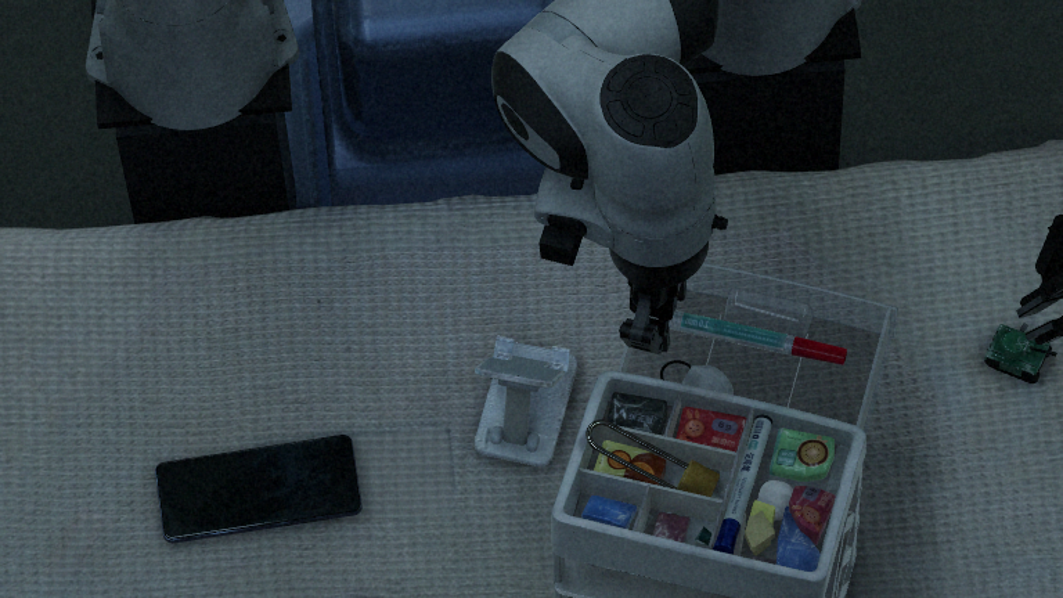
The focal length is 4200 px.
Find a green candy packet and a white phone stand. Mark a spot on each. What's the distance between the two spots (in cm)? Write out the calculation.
Green candy packet: at (789, 456), depth ≈ 325.4 cm
White phone stand: at (518, 382), depth ≈ 339.4 cm
Offset across the image ≈ 21.8 cm
Depth offset = 339.4 - 325.4 = 14.0 cm
Total distance = sqrt(offset across the image^2 + depth offset^2) = sqrt(21.8^2 + 14.0^2) = 25.9 cm
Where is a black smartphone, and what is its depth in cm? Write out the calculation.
Position in the image: (303, 494)
Edge pixels: (159, 504), (356, 473)
Apparent size = sqrt((356 - 159)^2 + (504 - 473)^2) = 199 px
Real size ≈ 16.5 cm
Depth = focal length * real size / apparent size = 4200 * 16.5 / 199 = 348.2 cm
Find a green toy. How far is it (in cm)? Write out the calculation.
Position in the image: (1026, 364)
Edge pixels: (993, 337), (1043, 362)
Apparent size = sqrt((1043 - 993)^2 + (362 - 337)^2) = 56 px
Real size ≈ 4.7 cm
Depth = focal length * real size / apparent size = 4200 * 4.7 / 56 = 352.5 cm
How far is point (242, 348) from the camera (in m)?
3.552
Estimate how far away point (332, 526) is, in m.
3.464
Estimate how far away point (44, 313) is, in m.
3.572
